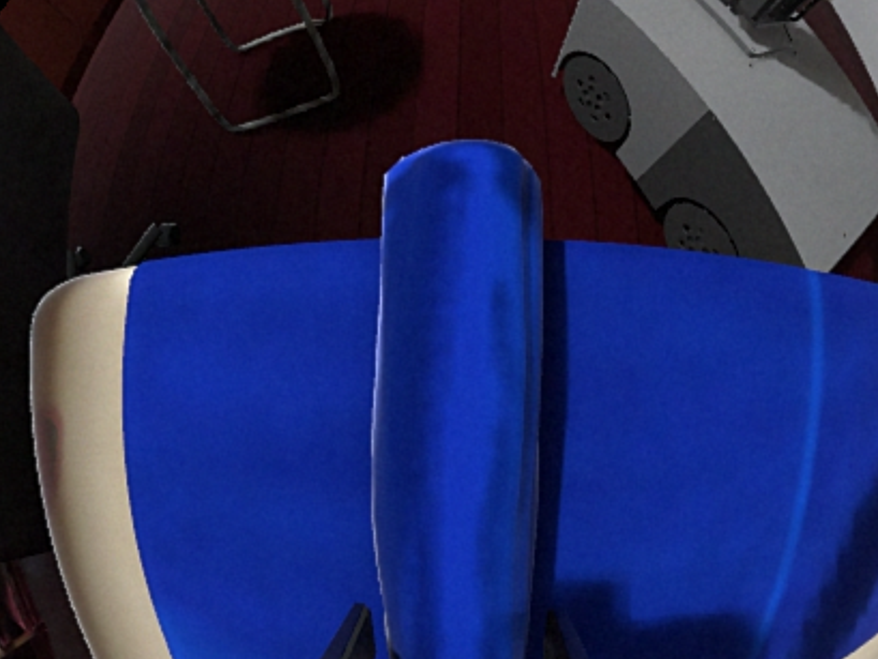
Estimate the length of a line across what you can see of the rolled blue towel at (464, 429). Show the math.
True span ≈ 4.7 cm
Opposite edges: (373, 427), (538, 432)
Apparent span = √((538 − 373)² + (432 − 427)²) = 165 px
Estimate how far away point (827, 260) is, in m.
0.420
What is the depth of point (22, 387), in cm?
20.6
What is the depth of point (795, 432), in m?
0.155
